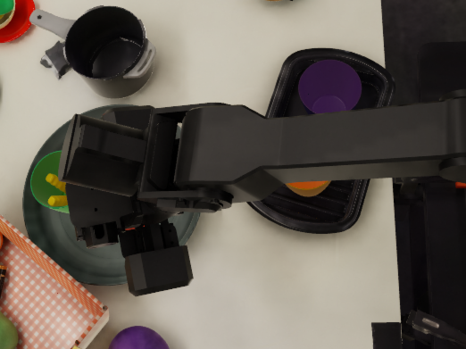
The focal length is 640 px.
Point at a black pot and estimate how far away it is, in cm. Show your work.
Pixel: (116, 70)
Edge pixels: (70, 65), (129, 10)
Span in the image = √((129 - 70)² + (65 - 10)²) = 81 px
Actual span ≈ 11.2 cm
Depth = focal length × actual span / span in the image = 640 × 11.2 / 81 = 88.5 cm
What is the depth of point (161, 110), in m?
0.516
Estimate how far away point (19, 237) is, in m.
0.796
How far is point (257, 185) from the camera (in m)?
0.465
